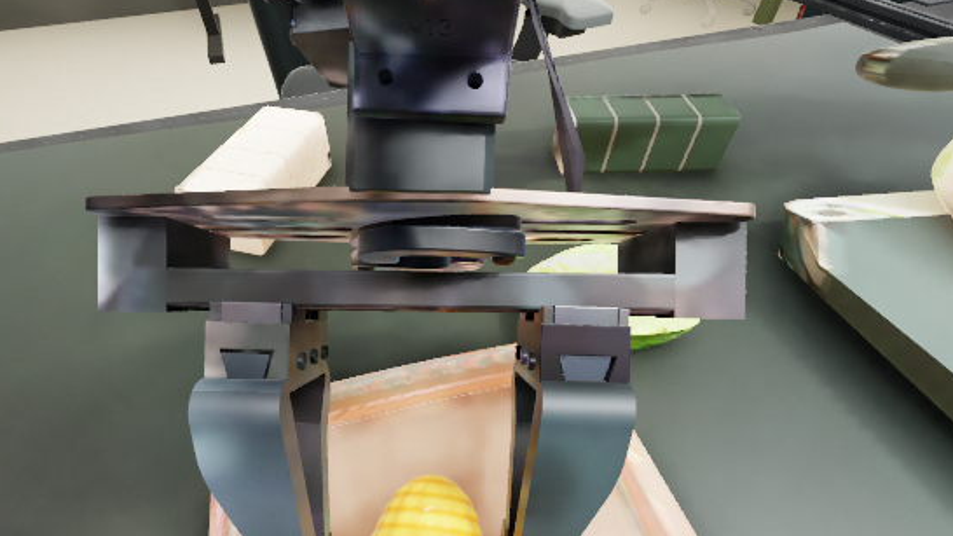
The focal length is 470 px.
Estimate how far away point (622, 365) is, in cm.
10.2
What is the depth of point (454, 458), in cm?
17.4
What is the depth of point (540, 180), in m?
0.294
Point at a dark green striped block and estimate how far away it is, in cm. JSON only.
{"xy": [604, 140], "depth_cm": 27.7}
